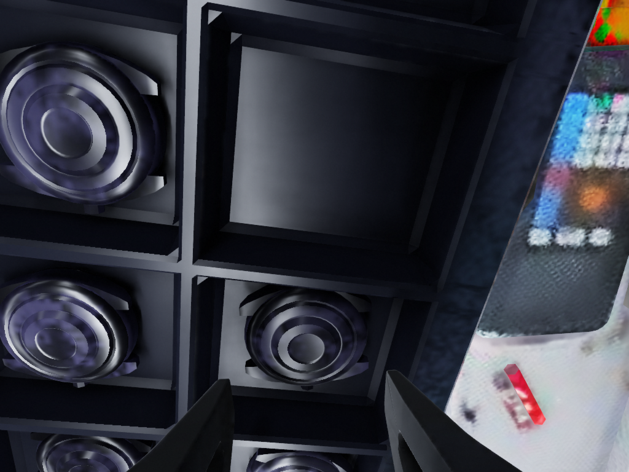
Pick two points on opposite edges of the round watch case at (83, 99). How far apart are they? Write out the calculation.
Actual span ≈ 3.9 cm
Edge pixels: (83, 43), (83, 204)
Span in the image = 204 - 43 = 161 px
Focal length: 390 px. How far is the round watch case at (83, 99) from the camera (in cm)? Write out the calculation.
Depth = focal length * actual span / span in the image = 390 * 3.9 / 161 = 9.4 cm
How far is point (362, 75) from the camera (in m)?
0.102
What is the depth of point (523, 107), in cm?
9.0
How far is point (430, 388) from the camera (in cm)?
12.3
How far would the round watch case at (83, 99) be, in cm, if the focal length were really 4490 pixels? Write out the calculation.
Depth = focal length * actual span / span in the image = 4490 * 3.9 / 161 = 108.8 cm
